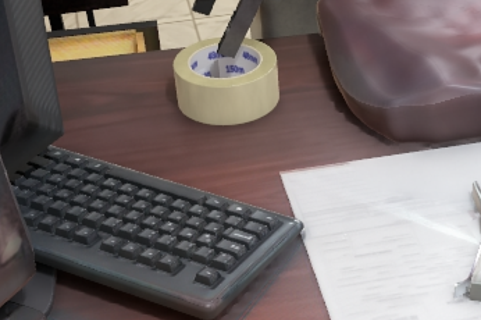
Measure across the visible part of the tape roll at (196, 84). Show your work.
Actual size ≈ 10.8 cm
Edge pixels: (175, 81), (278, 81)
Size in the image = 278 - 175 = 103 px
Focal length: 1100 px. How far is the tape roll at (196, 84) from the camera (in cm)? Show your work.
Depth = focal length · actual size / size in the image = 1100 · 10.8 / 103 = 115.3 cm
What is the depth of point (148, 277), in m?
0.91
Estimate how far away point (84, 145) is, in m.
1.14
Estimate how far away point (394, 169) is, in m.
1.09
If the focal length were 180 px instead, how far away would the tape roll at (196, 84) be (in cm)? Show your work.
Depth = focal length · actual size / size in the image = 180 · 10.8 / 103 = 18.9 cm
